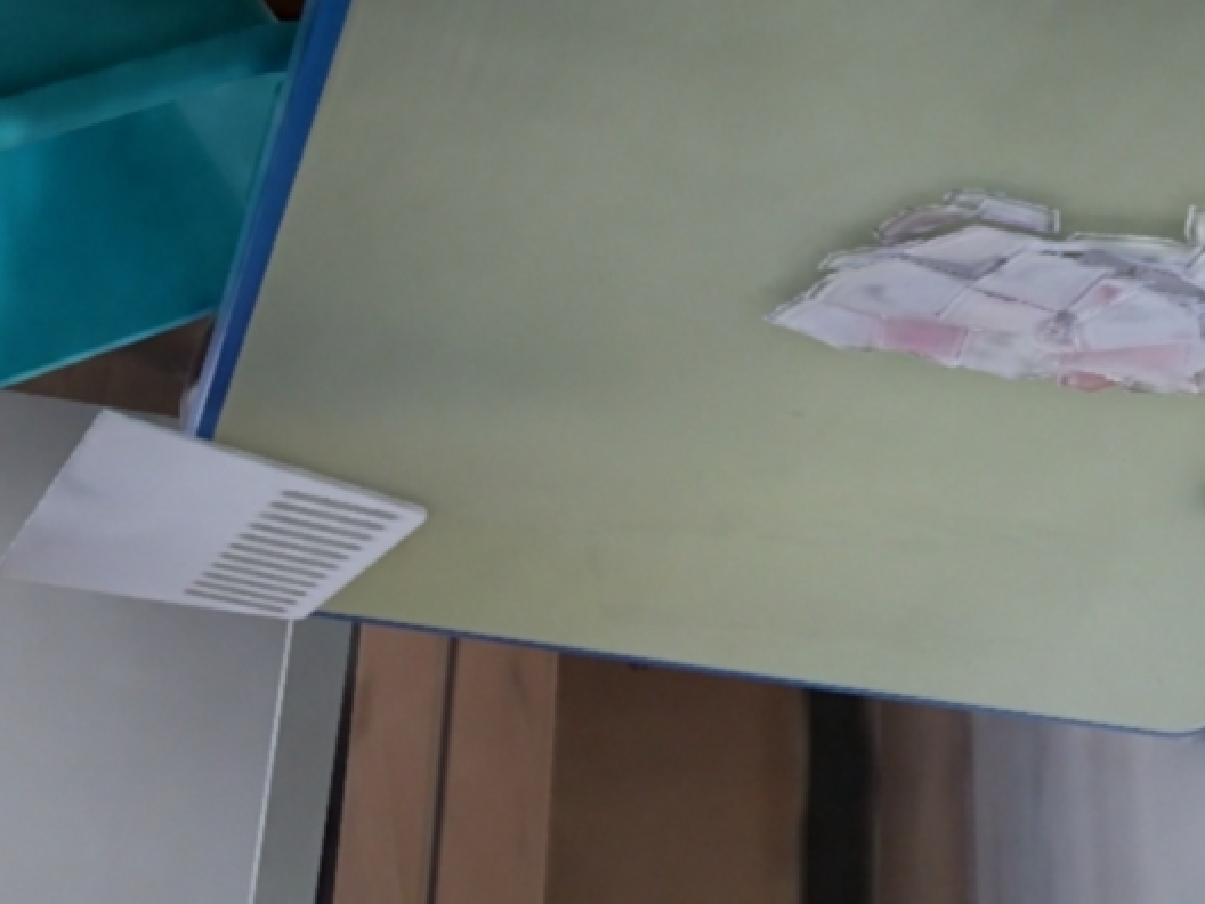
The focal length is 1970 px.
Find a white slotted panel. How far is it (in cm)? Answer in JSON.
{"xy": [224, 535], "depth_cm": 70.0}
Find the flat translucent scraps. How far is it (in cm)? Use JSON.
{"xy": [1153, 364], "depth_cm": 50.7}
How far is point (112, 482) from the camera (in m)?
0.663
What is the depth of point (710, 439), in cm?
60.0
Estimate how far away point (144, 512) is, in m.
0.686
